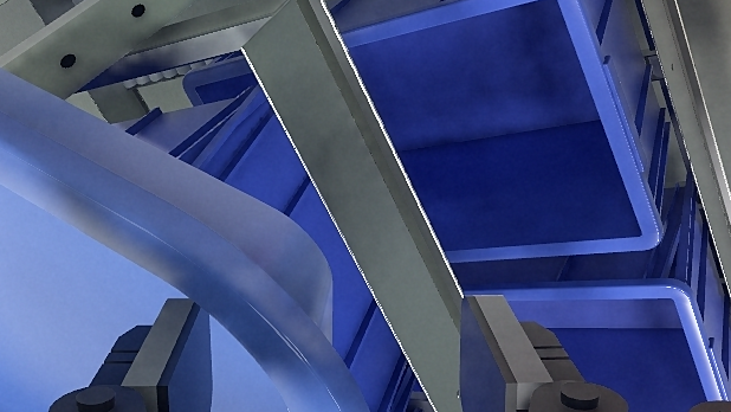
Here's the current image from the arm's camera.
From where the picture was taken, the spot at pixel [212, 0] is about 71.3 inches away.
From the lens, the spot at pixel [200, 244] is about 4.5 inches away.
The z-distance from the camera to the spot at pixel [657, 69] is 43.5 inches.
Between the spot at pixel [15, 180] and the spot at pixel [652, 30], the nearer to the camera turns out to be the spot at pixel [15, 180].
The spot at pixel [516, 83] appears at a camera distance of 47.0 inches.
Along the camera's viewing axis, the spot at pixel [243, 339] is 4.8 inches out.
